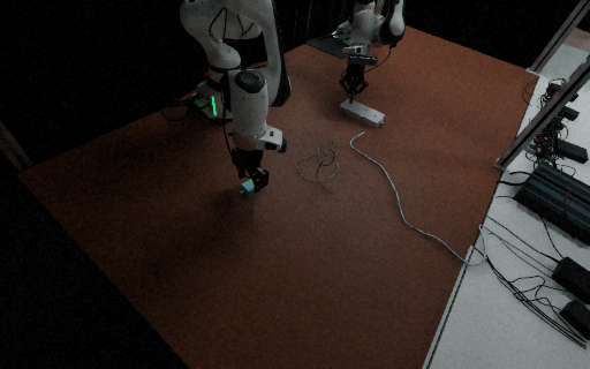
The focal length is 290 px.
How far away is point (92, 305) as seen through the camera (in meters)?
1.334

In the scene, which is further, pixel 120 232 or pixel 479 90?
pixel 479 90

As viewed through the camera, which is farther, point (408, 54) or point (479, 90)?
point (408, 54)

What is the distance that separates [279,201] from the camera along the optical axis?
35.82 inches

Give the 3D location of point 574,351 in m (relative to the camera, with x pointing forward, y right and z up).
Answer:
(0.716, 0.687, -0.409)

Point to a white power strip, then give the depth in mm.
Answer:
(362, 114), 1239 mm

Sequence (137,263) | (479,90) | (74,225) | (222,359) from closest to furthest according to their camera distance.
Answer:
(222,359)
(137,263)
(74,225)
(479,90)

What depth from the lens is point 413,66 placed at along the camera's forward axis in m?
1.682

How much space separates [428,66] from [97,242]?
5.946ft

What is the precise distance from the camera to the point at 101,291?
1378 millimetres

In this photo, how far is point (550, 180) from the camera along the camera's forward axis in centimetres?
107.5

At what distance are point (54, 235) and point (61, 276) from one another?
0.839ft

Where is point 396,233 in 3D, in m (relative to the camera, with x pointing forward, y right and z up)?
(0.883, 0.309, -0.148)

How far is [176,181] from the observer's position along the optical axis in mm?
912

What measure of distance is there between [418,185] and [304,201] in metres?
0.427

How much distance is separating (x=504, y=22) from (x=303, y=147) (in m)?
1.705

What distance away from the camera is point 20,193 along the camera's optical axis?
1.673m

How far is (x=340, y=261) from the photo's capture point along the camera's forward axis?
0.798 metres
